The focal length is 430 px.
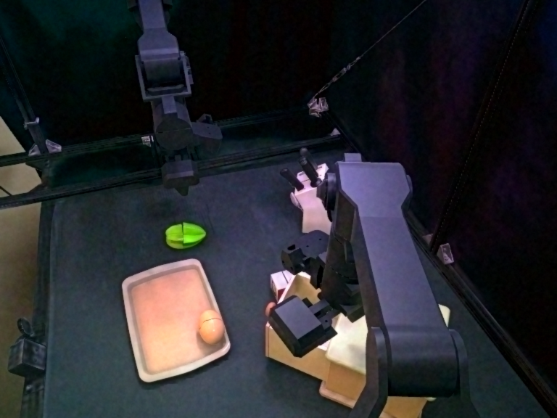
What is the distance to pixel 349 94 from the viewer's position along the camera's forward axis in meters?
1.097

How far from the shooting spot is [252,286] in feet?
2.669

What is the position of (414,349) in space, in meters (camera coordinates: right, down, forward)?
(0.074, 0.076, 0.234)

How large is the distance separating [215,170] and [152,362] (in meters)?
0.510

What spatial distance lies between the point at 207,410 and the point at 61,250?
0.456 metres

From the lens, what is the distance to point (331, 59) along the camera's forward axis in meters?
1.149

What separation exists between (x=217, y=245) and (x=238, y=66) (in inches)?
19.73

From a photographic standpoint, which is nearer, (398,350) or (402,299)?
(398,350)

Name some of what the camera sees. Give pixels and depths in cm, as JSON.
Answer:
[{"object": "brown egg", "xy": [215, 335], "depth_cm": 69.7}, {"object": "pink tray", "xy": [162, 346], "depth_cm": 71.8}, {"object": "toy knife", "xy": [298, 183], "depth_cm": 83.4}]

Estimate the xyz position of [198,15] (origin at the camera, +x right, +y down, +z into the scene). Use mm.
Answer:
(-195, -471, 1053)

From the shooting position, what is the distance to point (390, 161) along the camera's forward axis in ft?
3.193

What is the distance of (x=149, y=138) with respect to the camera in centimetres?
113.3

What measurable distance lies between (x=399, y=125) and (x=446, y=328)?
720 millimetres

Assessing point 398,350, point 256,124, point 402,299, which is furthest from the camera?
point 256,124

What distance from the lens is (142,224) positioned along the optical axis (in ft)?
3.048

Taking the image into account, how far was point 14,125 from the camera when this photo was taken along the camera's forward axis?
1.053 metres

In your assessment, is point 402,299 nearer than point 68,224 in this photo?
Yes

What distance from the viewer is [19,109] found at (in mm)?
1029
